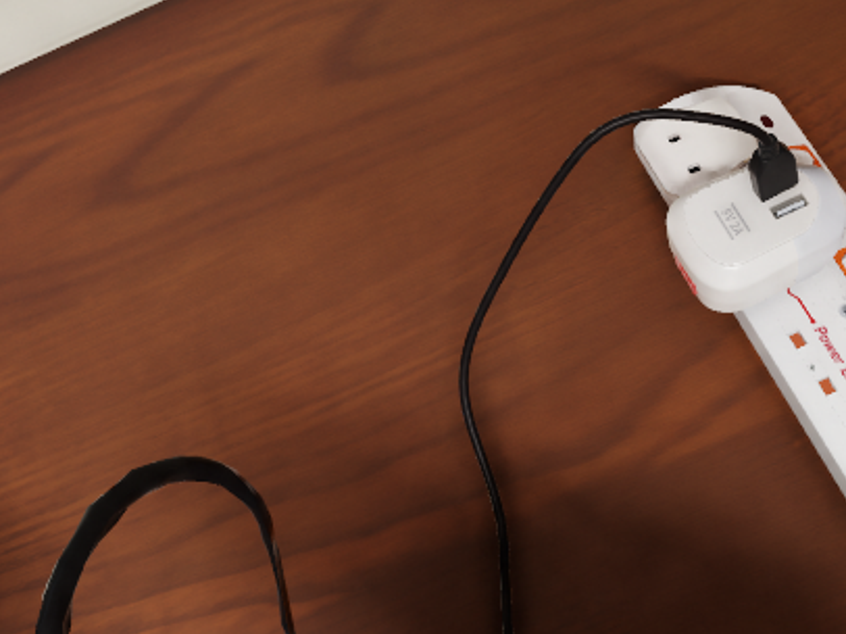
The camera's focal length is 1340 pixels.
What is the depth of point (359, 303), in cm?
62.8
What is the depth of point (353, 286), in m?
0.633
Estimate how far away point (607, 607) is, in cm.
53.4
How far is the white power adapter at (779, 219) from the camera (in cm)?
51.7
